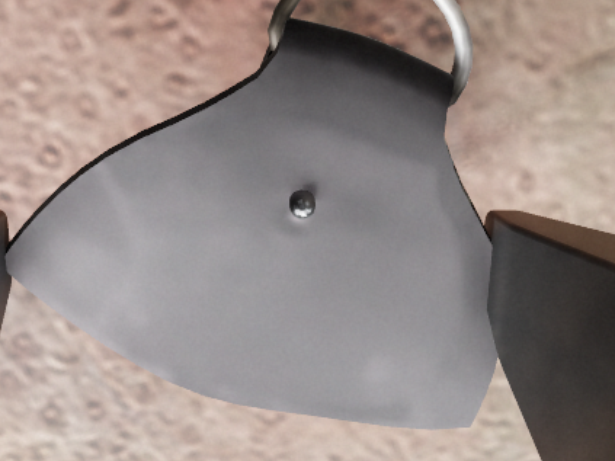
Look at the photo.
Q1. 30 cm: is the point at (38, 2) farther than that from the camera? Return a boolean.
A1. False

Q2. 30 cm: is the point at (262, 259) farther than that from the camera? Return a boolean.
A2. False

Q3. 8 cm: is the point at (380, 60) farther than that from the camera? Return a boolean.
A3. True

Q4. 7 cm: is the point at (580, 247) farther than that from the camera? Return a boolean.
A4. True

Q5. 8 cm: is the point at (486, 19) farther than that from the camera? Return a boolean.
A5. True

Q6. 30 cm: is the point at (192, 172) farther than that from the camera? Return a boolean.
A6. False

Q7. What's the depth to the point at (540, 405)? Use cm.
A7. 14.1 cm

